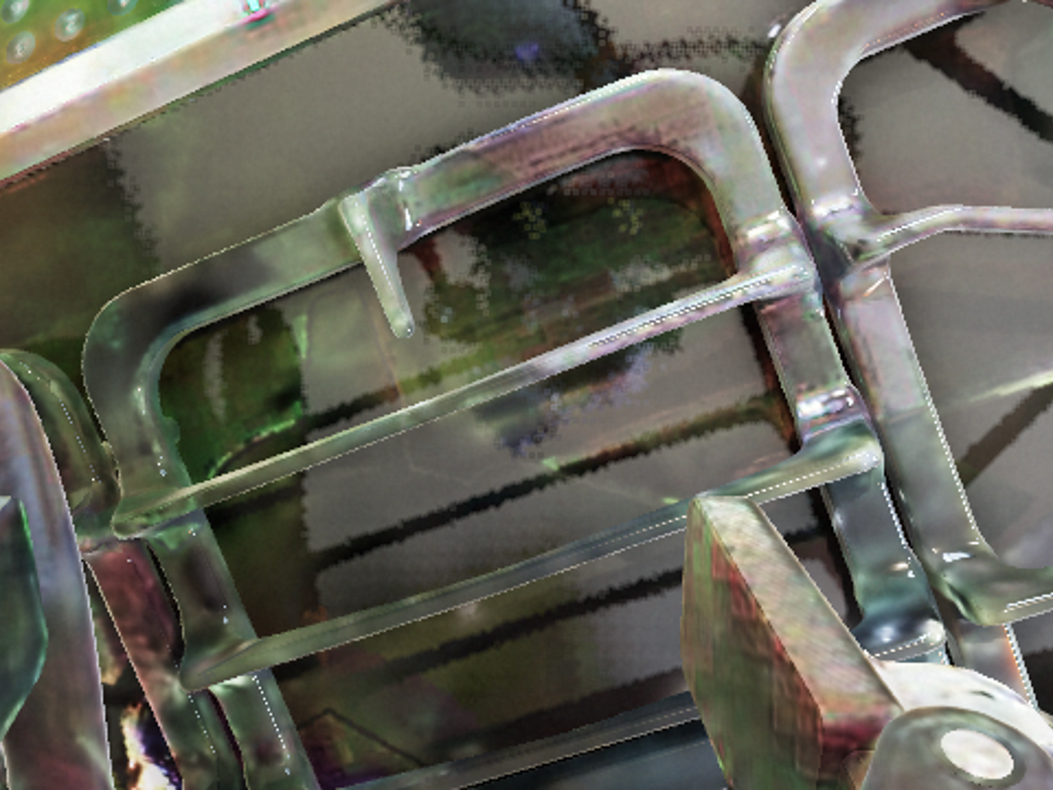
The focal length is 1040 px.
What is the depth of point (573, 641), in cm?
33.6
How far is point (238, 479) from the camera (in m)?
0.286
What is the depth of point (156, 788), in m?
0.367
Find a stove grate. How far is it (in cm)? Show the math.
Position in the image: (744, 178)
Opposite edges: (173, 593), (837, 352)
Apparent size = √((837 - 173)² + (593 - 352)²) = 706 px
True size ≈ 20.8 cm
Distance from the camera = focal length · true size / apparent size = 1040 · 20.8 / 706 = 30.6 cm
